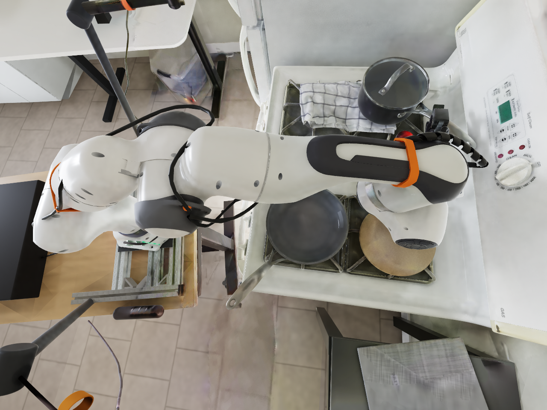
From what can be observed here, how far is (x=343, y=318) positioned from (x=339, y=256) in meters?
0.97

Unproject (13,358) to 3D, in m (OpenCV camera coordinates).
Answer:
(-0.398, 0.235, 0.356)

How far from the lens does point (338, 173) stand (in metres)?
0.31

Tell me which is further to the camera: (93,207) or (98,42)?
(98,42)

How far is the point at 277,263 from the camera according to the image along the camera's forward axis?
2.095ft

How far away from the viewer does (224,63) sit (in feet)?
6.63

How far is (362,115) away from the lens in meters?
0.70

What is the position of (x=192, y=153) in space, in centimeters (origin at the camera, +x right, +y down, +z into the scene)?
(-10.6, -6.7, 30.2)

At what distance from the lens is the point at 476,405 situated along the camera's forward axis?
63.5 cm

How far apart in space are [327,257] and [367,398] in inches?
18.24

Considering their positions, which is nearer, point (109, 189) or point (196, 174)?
point (196, 174)

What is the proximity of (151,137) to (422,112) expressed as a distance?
0.62 m

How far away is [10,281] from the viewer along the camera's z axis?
0.80m

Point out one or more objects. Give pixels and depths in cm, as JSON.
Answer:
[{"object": "burner grate", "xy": [289, 80], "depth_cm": 76.9}, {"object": "glass saucepan lid", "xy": [395, 90], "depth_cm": 60.0}, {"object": "dark grey frying pan", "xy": [312, 242], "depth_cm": 61.0}, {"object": "oven knob", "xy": [518, 168], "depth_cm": 42.3}, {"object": "black saucepan", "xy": [380, 112], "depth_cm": 62.7}]

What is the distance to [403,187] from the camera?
341 mm

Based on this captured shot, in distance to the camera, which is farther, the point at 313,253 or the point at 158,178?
the point at 313,253

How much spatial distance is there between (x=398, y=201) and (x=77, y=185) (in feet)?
1.67

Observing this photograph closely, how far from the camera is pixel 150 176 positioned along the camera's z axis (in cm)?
34.6
